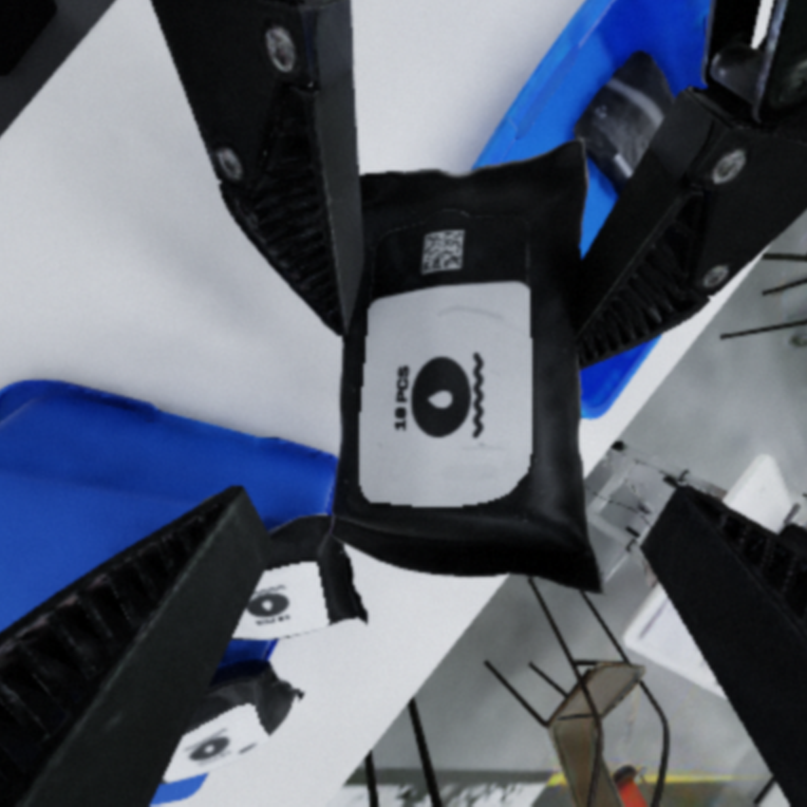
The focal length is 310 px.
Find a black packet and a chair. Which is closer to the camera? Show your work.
Black packet: at (489, 489), depth ≈ 8.6 cm
Chair: at (622, 674), depth ≈ 143.0 cm
Depths: 8.6 < 143.0
Closer to the camera: black packet
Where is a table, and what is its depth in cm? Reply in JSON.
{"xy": [757, 495], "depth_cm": 80.2}
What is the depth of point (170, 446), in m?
0.225
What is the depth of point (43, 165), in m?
0.190
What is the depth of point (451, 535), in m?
0.095
